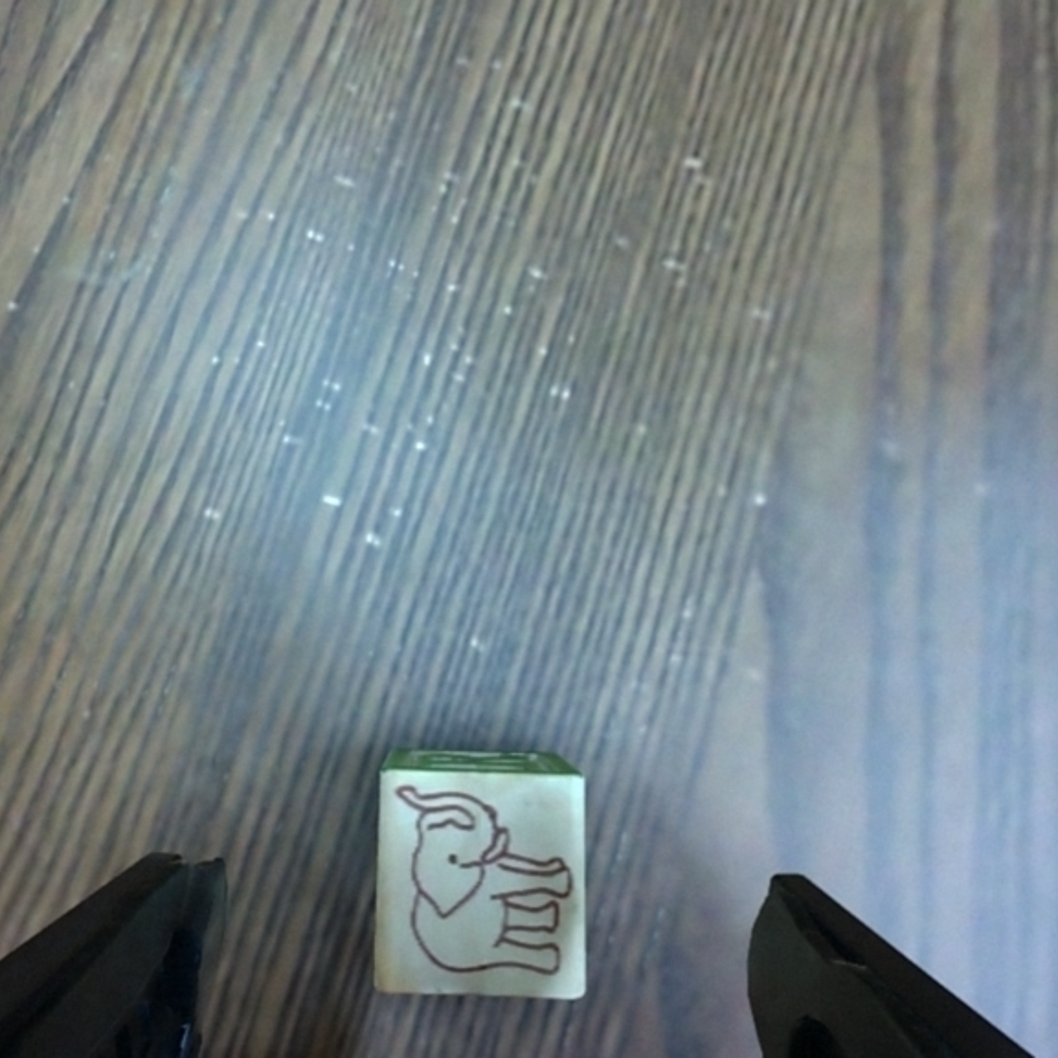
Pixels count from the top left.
width of the cream cube at pixel [454, 908]? Give it in centimeters. No need to be exact. Return JSON.
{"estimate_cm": 3}

Compute the depth of the cream cube at pixel [454, 908] in camera coordinates. Give it in centimeters. No need to be exact. Return JSON.
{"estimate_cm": 12}

